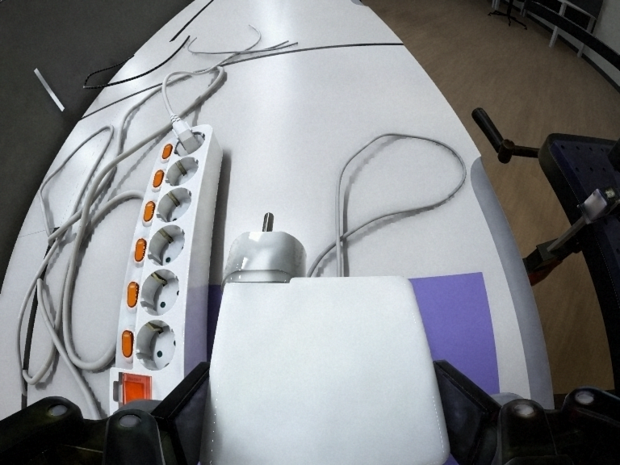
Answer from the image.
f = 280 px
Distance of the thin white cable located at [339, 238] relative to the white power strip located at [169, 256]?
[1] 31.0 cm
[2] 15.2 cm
[2] 15.2 cm
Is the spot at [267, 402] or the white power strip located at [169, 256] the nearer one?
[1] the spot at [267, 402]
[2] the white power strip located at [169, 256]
[1] the spot at [267, 402]
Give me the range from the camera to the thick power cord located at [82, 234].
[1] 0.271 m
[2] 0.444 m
[1] 0.271 m
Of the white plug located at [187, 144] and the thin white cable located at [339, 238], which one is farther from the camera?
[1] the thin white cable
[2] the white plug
[2] the white plug
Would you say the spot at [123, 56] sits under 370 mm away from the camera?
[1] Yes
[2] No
[2] No
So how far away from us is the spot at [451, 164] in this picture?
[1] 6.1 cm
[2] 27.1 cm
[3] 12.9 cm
[2] 27.1 cm
